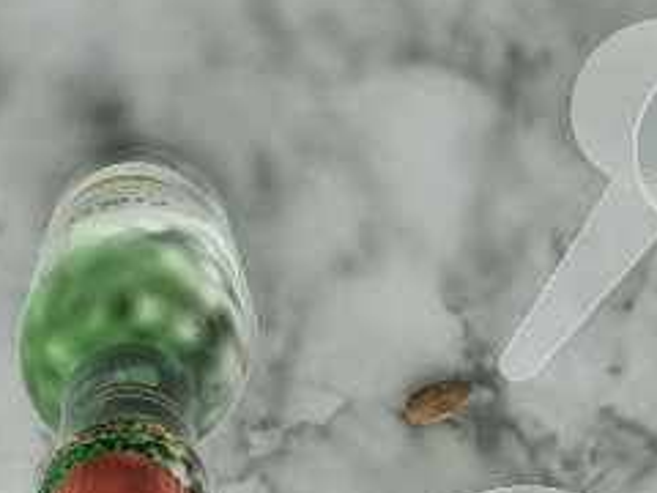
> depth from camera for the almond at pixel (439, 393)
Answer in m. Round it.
0.36 meters.
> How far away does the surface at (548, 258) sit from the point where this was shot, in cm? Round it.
36 centimeters.
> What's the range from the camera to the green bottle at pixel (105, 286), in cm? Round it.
24 centimeters.
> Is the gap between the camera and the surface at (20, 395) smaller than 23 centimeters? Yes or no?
No.
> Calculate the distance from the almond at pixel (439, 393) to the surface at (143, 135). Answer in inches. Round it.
4 inches.
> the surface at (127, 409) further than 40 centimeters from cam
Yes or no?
No.
